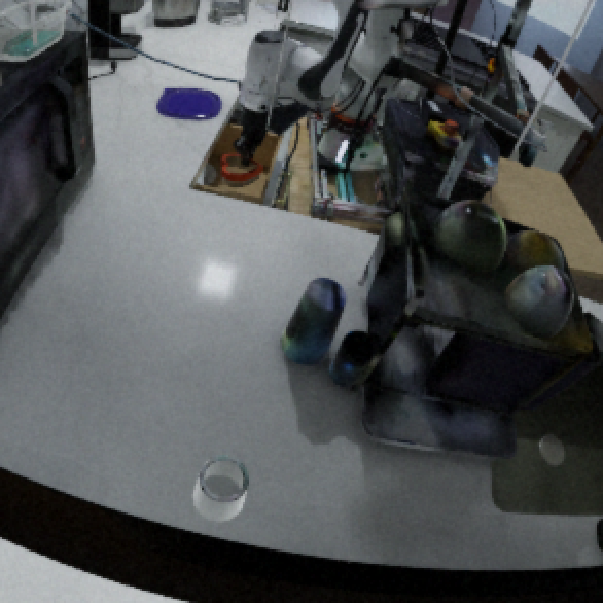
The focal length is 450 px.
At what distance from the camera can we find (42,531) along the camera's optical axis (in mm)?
1156

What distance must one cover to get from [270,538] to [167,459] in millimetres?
174

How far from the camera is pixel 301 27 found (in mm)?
1778

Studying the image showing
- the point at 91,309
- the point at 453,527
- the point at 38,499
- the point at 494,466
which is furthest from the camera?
the point at 38,499

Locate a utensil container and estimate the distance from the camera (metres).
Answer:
(184, 3), 1.408 metres

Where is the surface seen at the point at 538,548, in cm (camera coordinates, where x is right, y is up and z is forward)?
(38.8, -39.6, 58.7)

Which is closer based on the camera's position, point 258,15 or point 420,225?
point 420,225

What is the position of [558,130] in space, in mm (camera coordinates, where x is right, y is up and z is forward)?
(1367, 883, 1998)

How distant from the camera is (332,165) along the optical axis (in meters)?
1.294

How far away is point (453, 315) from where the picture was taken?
506 mm

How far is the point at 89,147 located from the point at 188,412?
567 mm

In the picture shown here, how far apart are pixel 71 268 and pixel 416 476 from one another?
667mm

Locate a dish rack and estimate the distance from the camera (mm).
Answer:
(402,274), 637 mm

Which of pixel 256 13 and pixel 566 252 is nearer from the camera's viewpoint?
pixel 566 252

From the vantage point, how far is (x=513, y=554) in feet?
1.889

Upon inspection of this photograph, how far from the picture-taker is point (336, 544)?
1.796 feet

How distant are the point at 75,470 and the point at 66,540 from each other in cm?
94.7

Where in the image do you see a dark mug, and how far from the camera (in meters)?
(346, 359), 0.640 meters

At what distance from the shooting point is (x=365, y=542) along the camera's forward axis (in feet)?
1.825

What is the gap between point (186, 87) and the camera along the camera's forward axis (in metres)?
1.176
